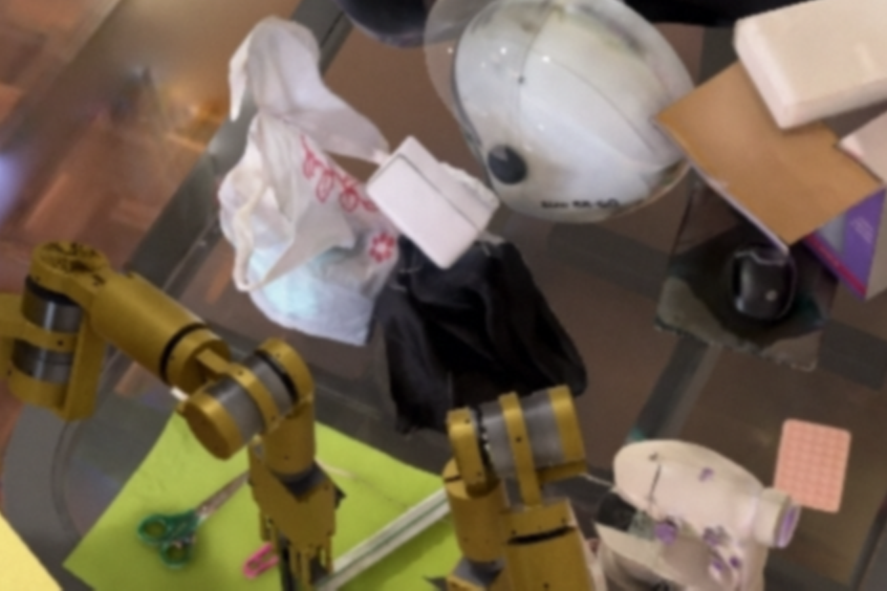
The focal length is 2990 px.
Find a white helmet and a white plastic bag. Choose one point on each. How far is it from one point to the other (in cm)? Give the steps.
White helmet: pixel (542, 99), depth ~ 315.1 cm
White plastic bag: pixel (349, 250), depth ~ 318.3 cm
Offset in the image plane ~ 25.9 cm
Depth offset = 318.3 - 315.1 = 3.2 cm
Total distance = sqrt(offset in the image plane**2 + depth offset**2) = sqrt(25.9**2 + 3.2**2) = 26.1 cm
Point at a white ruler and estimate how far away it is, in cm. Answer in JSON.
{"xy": [426, 514], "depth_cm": 302.1}
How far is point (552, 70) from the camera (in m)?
3.150
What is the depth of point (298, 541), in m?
2.813
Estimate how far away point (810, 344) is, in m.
3.170
